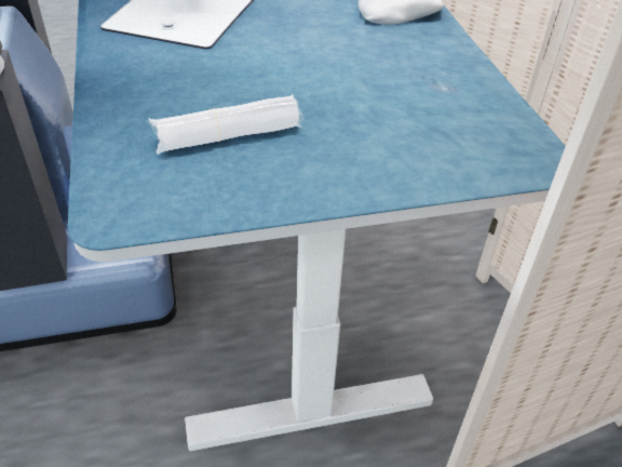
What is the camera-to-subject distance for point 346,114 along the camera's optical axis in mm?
1067

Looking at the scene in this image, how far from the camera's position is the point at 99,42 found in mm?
1209

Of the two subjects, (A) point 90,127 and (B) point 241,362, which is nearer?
(A) point 90,127

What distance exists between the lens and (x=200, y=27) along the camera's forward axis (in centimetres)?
125.3

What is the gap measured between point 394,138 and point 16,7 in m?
0.99

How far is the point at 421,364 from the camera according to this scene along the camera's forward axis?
1610 mm

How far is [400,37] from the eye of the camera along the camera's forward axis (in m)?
1.25

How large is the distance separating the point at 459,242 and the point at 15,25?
1.27 m

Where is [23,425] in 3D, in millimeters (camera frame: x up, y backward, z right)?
(-427, -1460, -642)

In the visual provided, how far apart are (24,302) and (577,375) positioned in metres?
1.15

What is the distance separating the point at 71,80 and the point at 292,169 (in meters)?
1.81

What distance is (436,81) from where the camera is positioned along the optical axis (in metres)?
1.15

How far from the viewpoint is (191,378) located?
61.43 inches

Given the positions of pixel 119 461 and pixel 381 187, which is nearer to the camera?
pixel 381 187

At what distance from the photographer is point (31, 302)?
1446 millimetres

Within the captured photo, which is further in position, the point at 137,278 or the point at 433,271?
the point at 433,271

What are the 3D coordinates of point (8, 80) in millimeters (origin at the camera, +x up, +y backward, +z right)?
(269, -1150, -532)
